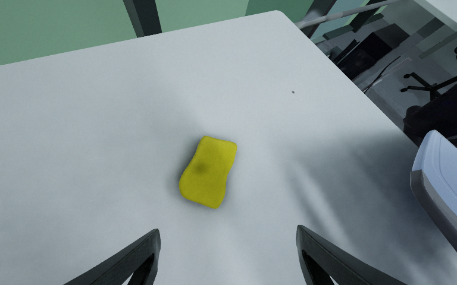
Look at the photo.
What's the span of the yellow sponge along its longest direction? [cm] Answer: 9.0 centimeters.
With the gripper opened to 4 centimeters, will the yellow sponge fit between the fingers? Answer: No.
